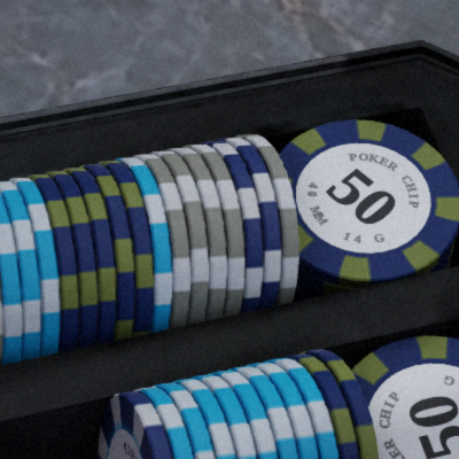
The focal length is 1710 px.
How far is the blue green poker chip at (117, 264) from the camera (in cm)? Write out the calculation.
True size ~ 3.3 cm
Endpoints: (98, 164), (131, 334)
Apparent size = sqrt((131 - 98)**2 + (334 - 164)**2) = 173 px
Distance from the camera = focal length * true size / apparent size = 1710 * 3.3 / 173 = 32.6 cm
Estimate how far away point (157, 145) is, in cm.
34.2
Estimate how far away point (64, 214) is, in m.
0.313
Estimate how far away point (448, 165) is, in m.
0.344
